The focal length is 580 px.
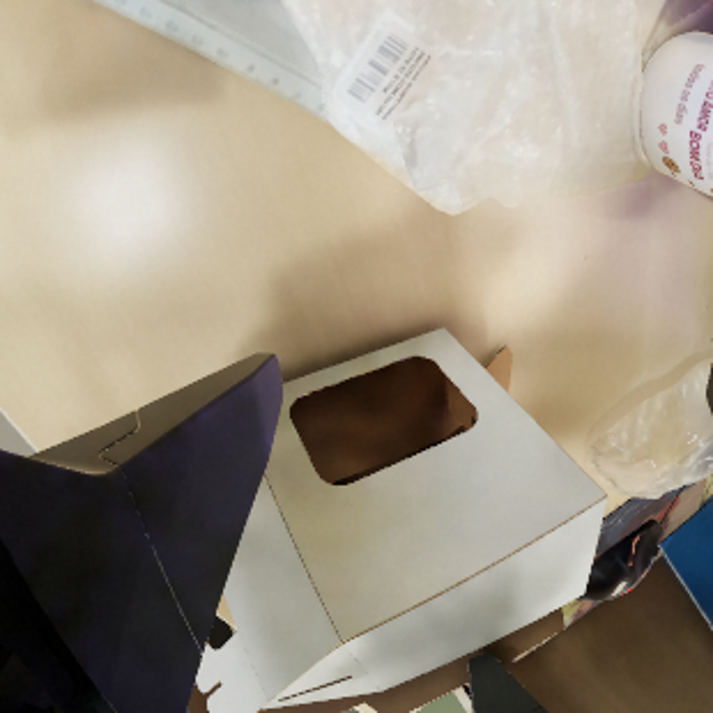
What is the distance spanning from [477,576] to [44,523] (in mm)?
149

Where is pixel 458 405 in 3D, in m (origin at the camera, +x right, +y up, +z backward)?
(0.051, -0.025, -0.288)

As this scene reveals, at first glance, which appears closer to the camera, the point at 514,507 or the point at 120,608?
the point at 120,608

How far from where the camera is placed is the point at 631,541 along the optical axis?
52.3cm

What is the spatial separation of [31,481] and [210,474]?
1.45 inches

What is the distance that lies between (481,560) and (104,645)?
13.9cm

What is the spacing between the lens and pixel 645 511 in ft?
1.67

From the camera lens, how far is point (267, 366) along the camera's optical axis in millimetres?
106

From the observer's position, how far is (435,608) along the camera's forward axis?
0.18 meters

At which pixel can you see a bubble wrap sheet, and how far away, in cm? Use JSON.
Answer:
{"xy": [422, 37], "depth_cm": 18.2}

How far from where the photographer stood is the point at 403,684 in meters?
0.23

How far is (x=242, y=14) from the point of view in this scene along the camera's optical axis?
16.6 cm

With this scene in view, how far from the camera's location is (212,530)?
86 millimetres

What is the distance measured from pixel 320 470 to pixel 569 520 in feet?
0.48

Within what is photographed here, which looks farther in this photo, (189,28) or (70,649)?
(189,28)

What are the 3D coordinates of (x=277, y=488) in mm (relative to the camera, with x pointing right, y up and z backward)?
(-30, -48, -209)

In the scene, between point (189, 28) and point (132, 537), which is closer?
point (132, 537)

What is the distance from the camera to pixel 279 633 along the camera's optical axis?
180 mm
